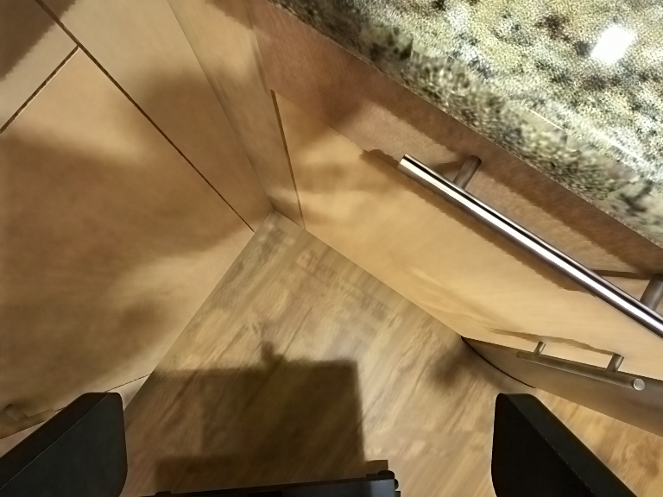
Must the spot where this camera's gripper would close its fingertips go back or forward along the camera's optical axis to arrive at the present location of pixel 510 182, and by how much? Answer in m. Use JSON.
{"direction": "forward", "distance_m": 0.132}

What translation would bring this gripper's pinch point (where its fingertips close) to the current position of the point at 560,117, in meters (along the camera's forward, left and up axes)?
(0.049, -0.090, 0.086)

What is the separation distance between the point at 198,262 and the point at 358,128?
502 millimetres

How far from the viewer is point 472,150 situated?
210 mm

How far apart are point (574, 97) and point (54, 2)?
0.291 metres

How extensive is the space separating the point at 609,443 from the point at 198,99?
121.3 centimetres

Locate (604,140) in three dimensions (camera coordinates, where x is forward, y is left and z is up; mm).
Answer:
(130, -100, 40)

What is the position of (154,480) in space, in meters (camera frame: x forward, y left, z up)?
(0.878, 0.439, -0.574)

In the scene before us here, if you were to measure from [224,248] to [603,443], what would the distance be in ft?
3.512

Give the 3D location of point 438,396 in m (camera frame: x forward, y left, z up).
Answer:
(0.924, -0.280, -0.386)

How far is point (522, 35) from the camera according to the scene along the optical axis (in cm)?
13.3

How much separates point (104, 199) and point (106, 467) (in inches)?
14.02

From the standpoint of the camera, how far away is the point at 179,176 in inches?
17.66

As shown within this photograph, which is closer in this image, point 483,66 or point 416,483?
point 483,66

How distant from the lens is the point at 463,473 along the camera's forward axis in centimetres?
89.6

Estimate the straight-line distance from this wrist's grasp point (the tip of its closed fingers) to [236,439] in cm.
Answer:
95.7

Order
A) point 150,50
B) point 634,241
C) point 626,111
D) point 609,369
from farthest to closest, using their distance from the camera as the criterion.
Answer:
point 609,369, point 150,50, point 634,241, point 626,111

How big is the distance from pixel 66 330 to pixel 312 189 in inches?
14.14

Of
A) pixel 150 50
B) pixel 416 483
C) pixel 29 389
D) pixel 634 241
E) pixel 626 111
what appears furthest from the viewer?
pixel 416 483

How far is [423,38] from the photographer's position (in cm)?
13.7

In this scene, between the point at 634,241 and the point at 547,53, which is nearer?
the point at 547,53

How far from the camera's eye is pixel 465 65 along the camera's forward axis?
0.444ft

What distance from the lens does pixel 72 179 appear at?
0.309m

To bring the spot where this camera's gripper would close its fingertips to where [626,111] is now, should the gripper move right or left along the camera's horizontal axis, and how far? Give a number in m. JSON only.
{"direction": "right", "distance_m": 0.112}

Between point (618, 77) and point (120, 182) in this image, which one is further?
point (120, 182)

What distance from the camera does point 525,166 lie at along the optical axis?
0.636 feet

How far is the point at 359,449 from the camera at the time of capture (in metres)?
0.899
